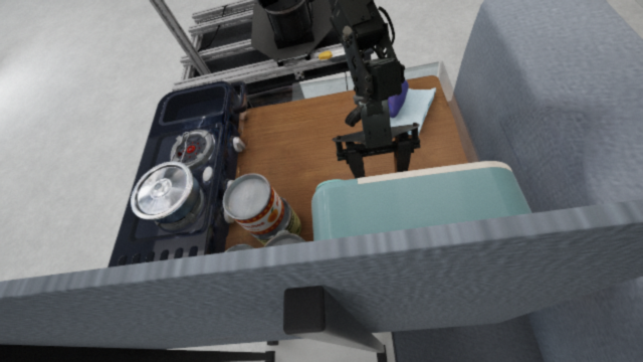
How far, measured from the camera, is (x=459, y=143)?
488mm

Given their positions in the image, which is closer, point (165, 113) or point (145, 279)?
point (145, 279)

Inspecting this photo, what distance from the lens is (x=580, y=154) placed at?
1.221ft

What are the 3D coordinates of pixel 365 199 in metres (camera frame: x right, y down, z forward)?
(0.044, 0.019, 0.303)

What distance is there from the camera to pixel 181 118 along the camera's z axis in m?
0.65

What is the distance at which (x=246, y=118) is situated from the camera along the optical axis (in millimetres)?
621

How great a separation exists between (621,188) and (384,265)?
1.205 feet

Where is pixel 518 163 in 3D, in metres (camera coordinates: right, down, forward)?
(0.321, -0.029, 0.490)

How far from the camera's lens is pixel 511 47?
1.601ft

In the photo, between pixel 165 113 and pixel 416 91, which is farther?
pixel 165 113

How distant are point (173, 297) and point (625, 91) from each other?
20.26 inches

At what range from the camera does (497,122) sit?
1.785ft

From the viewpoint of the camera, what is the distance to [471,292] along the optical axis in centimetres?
20.3

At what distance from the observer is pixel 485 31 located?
558mm

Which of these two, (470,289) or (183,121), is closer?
(470,289)

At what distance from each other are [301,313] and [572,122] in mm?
434

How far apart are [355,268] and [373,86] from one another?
21.1 cm

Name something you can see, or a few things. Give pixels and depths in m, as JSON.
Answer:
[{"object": "silver saucepan", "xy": [181, 210], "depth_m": 0.449}, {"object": "silver pot lid", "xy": [164, 186], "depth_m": 0.461}]
